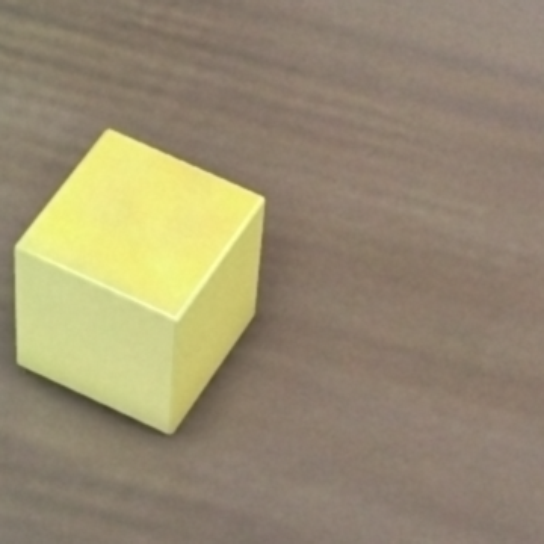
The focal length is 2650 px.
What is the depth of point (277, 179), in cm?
46.1
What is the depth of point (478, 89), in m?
0.479
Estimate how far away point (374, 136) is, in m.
0.469
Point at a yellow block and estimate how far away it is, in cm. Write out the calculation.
Position in the image: (124, 284)
Edge pixels: (81, 394), (188, 163)
Size in the image = √((188 − 81)² + (394 − 163)²) = 255 px
Physical size ≈ 4.1 cm
Distance from the camera = focal length × physical size ÷ size in the image = 2650 × 4.1 ÷ 255 = 42.6 cm
